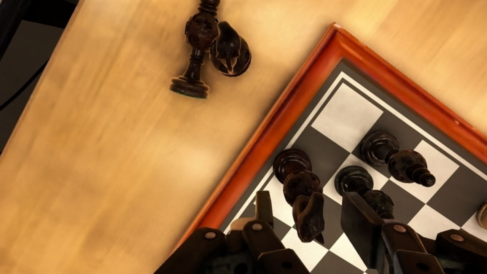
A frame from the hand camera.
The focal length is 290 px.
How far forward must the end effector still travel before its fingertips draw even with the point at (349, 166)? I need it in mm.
roughly 70 mm
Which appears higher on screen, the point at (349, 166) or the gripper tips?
the point at (349, 166)
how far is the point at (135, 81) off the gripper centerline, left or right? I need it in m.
left by 0.125 m
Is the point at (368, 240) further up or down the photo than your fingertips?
down
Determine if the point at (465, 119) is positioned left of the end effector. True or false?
false
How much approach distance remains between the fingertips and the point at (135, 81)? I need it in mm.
roughly 89 mm
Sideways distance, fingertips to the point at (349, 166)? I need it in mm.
right by 49 mm
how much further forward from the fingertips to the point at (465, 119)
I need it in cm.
roughly 9.2 cm
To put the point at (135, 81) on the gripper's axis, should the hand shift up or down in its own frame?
up
